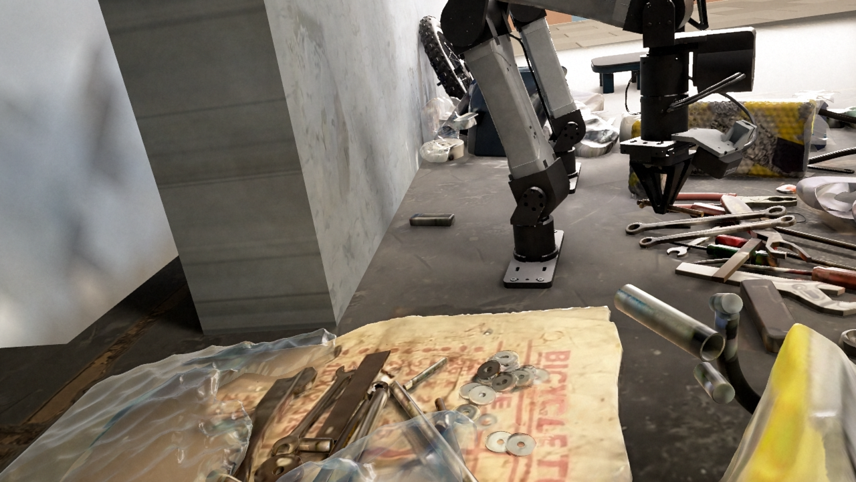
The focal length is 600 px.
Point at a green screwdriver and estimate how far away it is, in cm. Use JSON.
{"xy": [725, 254], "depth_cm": 84.3}
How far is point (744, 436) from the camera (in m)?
0.415
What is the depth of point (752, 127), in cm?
70.2
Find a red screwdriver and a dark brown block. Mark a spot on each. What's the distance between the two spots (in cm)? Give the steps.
Red screwdriver: at (846, 280), depth ≈ 72.6 cm
Dark brown block: at (770, 318), depth ≈ 66.2 cm
Offset in the image plane ≈ 13.4 cm
Depth offset = 72.6 - 66.2 = 6.4 cm
Total distance = √(offset in the image plane² + depth offset²) = √(13.4² + 6.4²) = 14.8 cm
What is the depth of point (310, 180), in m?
0.778
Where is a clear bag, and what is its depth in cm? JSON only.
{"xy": [151, 434], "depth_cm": 58.7}
